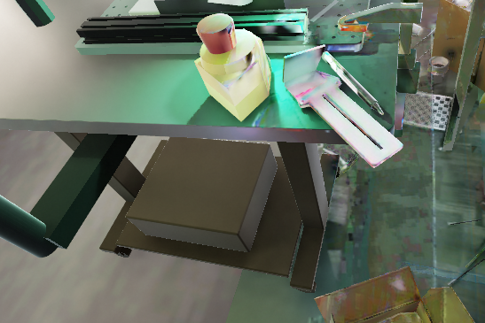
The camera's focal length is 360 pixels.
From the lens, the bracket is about 443 millimeters away.
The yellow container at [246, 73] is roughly 110 millimeters across.
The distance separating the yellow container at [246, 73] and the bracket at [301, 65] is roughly 78 millimeters.
